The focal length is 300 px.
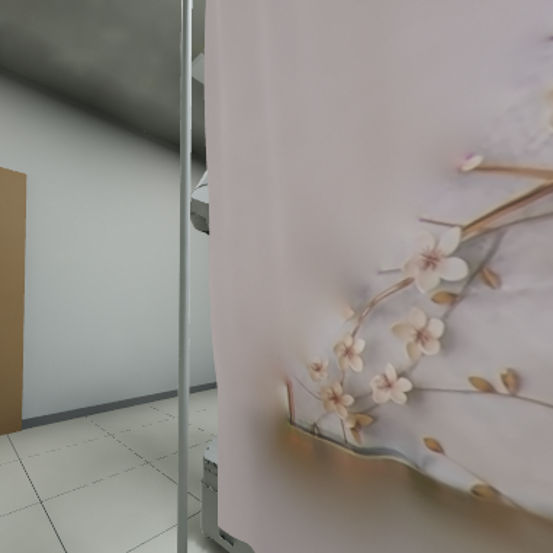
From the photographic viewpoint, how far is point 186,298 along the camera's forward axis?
0.599m

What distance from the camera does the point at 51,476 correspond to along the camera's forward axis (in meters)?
1.356

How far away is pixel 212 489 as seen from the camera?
3.363ft

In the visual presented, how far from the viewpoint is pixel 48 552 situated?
2.894 ft

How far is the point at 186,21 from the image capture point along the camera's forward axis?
2.273ft

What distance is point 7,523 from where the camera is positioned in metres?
0.994

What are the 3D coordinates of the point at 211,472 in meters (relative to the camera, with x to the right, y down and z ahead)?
(-0.302, 0.803, 1.049)

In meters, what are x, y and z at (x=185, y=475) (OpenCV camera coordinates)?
(-0.211, 0.425, 0.540)

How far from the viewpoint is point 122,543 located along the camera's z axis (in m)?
0.969

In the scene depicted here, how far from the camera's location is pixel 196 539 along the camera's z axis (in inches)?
40.91

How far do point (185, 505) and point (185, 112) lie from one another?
0.819 m

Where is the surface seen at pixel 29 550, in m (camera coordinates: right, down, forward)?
(-0.986, 1.081, 0.876)

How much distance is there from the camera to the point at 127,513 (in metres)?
1.141
